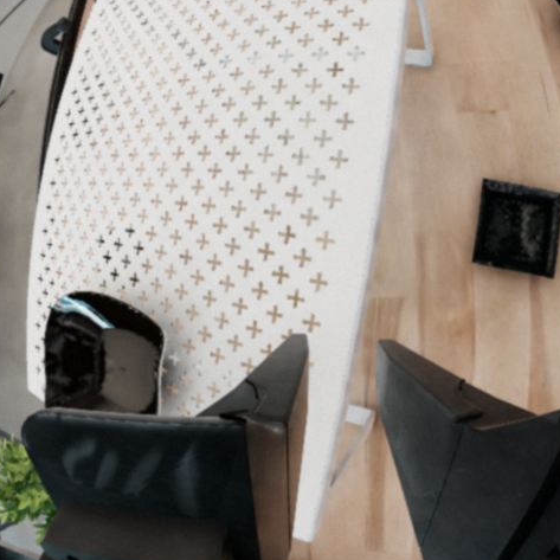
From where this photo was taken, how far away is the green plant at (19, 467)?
0.314 m
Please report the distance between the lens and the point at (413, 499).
0.070 m
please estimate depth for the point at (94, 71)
0.208 m
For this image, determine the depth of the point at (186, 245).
0.172 m
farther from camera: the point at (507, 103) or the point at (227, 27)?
the point at (507, 103)
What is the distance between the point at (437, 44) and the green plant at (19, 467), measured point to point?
0.575 m
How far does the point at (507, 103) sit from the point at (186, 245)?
0.260 m
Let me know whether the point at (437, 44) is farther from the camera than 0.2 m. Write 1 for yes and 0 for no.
1
